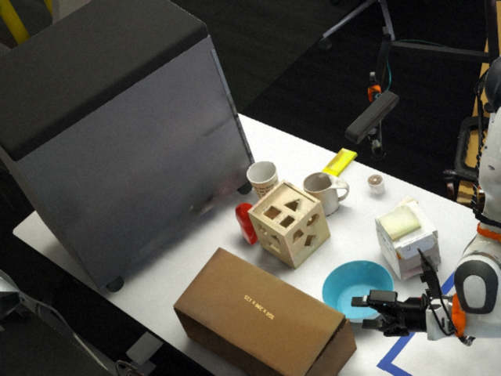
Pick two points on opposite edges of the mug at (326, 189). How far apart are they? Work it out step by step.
Real size ≈ 11.4 cm
Edges: (314, 173), (339, 204)
Apparent size = √((339 − 314)² + (204 − 173)²) = 40 px
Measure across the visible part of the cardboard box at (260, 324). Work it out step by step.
Real size ≈ 42.8 cm
Edges: (188, 285), (341, 368)
Apparent size = √((341 − 188)² + (368 − 285)²) = 174 px
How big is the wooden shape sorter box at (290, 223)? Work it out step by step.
Real size ≈ 20.2 cm
Edges: (263, 196), (316, 249)
Apparent size = √((316 − 263)² + (249 − 196)²) = 75 px
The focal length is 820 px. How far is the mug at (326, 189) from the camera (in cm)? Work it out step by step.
Distance = focal length × real size / apparent size = 820 × 11.4 / 40 = 233.7 cm
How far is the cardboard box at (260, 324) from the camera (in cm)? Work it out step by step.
Distance = focal length × real size / apparent size = 820 × 42.8 / 174 = 201.7 cm
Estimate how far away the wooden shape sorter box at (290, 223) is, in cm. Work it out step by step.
Distance = focal length × real size / apparent size = 820 × 20.2 / 75 = 220.9 cm
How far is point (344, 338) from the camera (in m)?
1.892
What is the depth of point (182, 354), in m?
2.096
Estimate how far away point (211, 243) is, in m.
2.318
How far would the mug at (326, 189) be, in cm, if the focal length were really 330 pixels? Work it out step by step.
Distance = focal length × real size / apparent size = 330 × 11.4 / 40 = 94.0 cm
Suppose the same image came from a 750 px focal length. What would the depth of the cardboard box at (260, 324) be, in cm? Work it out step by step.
Distance = focal length × real size / apparent size = 750 × 42.8 / 174 = 184.5 cm
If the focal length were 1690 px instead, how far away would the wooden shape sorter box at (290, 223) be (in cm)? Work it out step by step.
Distance = focal length × real size / apparent size = 1690 × 20.2 / 75 = 455.2 cm
